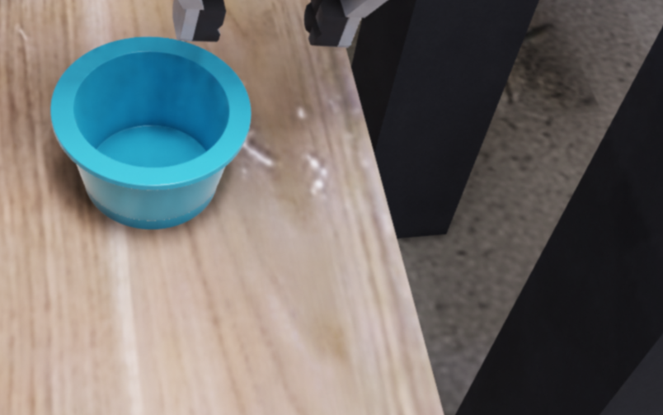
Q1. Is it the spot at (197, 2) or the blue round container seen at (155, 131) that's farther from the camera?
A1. blue round container seen at (155, 131)

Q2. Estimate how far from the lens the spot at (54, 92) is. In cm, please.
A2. 40

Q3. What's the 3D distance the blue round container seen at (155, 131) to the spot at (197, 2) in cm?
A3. 10

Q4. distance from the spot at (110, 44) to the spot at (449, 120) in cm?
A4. 90

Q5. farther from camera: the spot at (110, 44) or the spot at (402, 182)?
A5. spot at (402, 182)

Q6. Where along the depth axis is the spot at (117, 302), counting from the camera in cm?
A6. 40

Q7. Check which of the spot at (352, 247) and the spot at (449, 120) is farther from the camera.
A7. spot at (449, 120)

